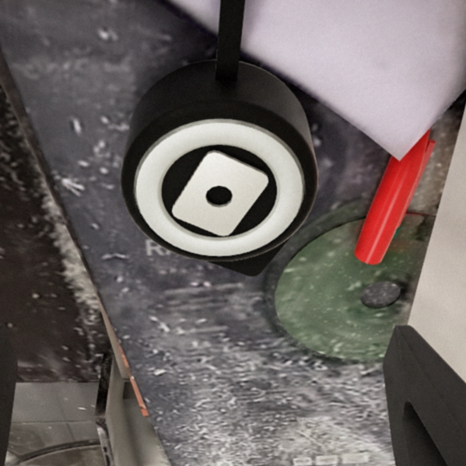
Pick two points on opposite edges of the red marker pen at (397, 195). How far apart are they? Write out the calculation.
Real span ≈ 1.2 cm
Opposite edges: (378, 187), (410, 201)
Span in the image = √((410 - 378)² + (201 - 187)²) = 35 px
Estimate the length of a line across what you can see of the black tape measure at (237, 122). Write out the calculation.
Real span ≈ 5.2 cm
Opposite edges: (161, 77), (318, 171)
Span in the image = √((318 - 161)² + (171 - 77)²) = 183 px
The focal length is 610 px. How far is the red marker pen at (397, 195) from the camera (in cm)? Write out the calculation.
Distance = focal length · real span / span in the image = 610 · 1.2 / 35 = 20.9 cm
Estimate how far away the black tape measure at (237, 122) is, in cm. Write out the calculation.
Distance = focal length · real span / span in the image = 610 · 5.2 / 183 = 17.3 cm
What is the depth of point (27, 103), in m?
0.189
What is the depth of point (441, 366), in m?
0.108
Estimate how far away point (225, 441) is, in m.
0.327
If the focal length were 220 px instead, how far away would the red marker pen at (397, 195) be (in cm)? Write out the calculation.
Distance = focal length · real span / span in the image = 220 · 1.2 / 35 = 7.5 cm
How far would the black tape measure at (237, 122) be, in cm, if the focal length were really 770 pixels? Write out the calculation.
Distance = focal length · real span / span in the image = 770 · 5.2 / 183 = 21.9 cm
